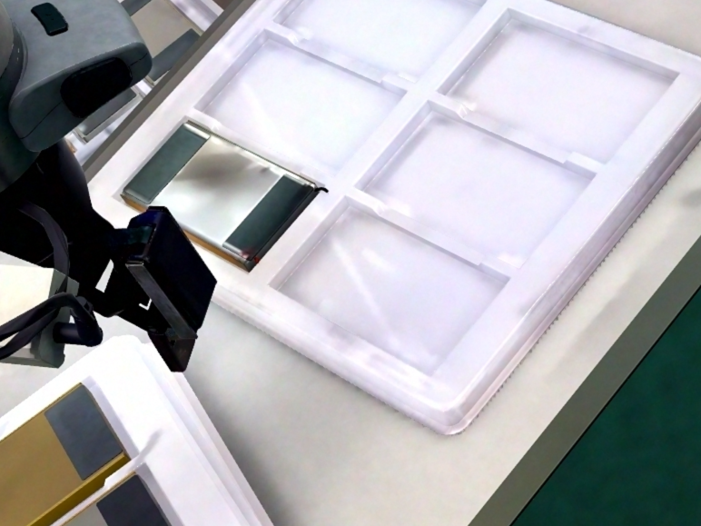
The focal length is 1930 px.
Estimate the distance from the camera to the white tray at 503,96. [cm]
approx. 110 centimetres

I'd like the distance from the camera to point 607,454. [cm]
approx. 94 centimetres

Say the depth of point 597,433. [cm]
approx. 95 centimetres

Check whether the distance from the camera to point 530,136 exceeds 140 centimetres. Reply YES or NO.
NO

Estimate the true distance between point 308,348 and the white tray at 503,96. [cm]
approx. 19 centimetres

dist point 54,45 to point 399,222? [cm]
approx. 32 centimetres

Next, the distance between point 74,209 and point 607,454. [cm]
approx. 29 centimetres

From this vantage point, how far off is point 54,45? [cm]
approx. 80 centimetres

